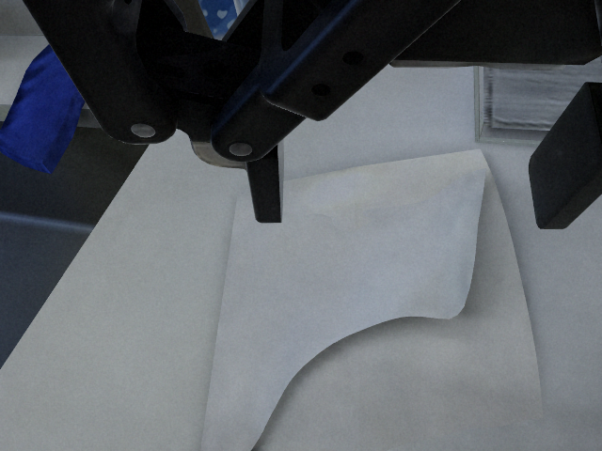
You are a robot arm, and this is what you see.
Input: The paper towel @ (406, 269) is further than the point at (173, 79) by how much?
Output: 6.7 inches
Input: camera to the point at (504, 329) distance pls
Output: 10.4 inches
Input: From this vantage point, how far off is the point at (20, 381)?
Output: 12.2 inches
Input: Depth reading at the point at (250, 370)?
Output: 11.0 inches
Input: Where along the depth axis is the point at (240, 257), counting from the camera?
Output: 12.7 inches
Input: Estimate the camera's range to the point at (278, 8).
Output: 4.0 inches
Input: Please report the distance between the lens and the point at (70, 30).
Output: 3.5 inches
